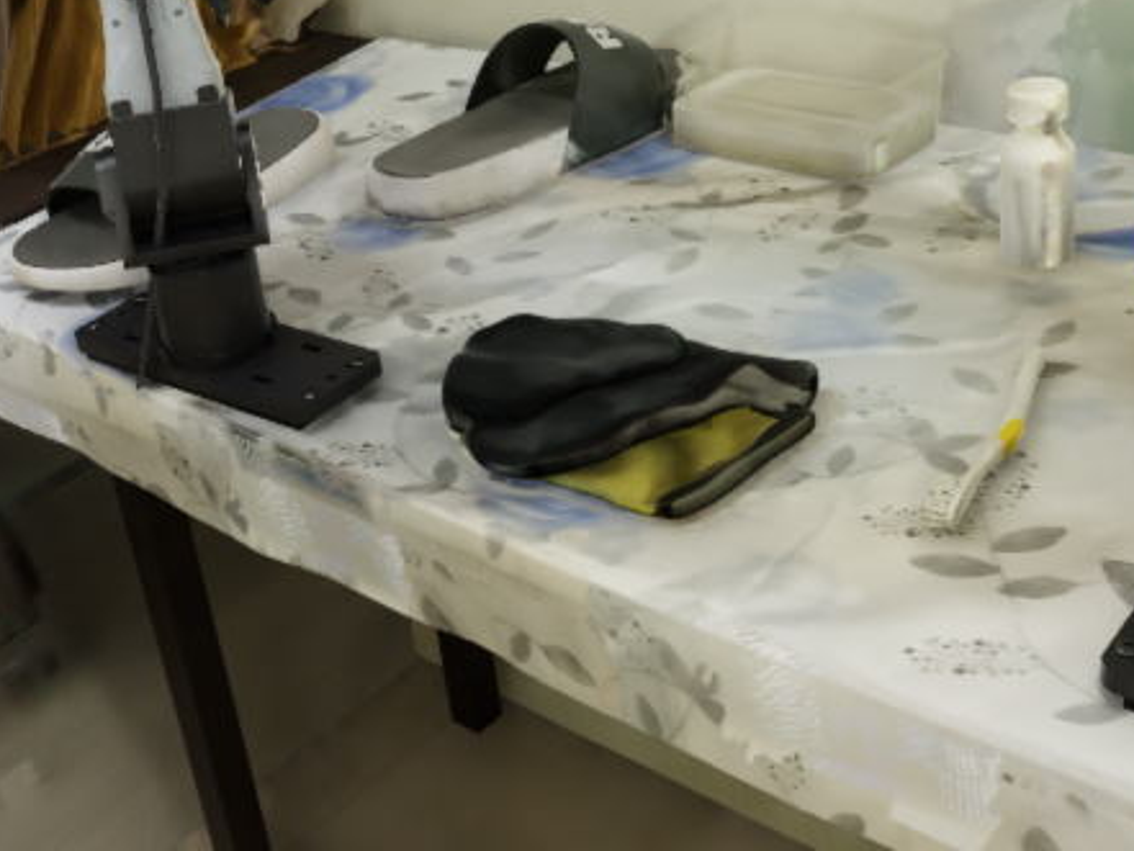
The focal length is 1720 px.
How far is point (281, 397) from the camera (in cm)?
92.9
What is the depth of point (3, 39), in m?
1.40
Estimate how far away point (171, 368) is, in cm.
97.9
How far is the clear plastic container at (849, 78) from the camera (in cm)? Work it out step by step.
Real span ≈ 16.9 cm
Edges: (681, 81), (938, 116)
Span in pixels = √((938 - 681)² + (116 - 81)²) = 259 px
Depth = focal length × real span / span in pixels = 1720 × 16.9 / 259 = 112.2 cm
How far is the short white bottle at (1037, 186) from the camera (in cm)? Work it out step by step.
Real span ≈ 7.9 cm
Edges: (1037, 129), (1037, 269)
Span in pixels = 269 - 129 = 140 px
Depth = focal length × real span / span in pixels = 1720 × 7.9 / 140 = 97.1 cm
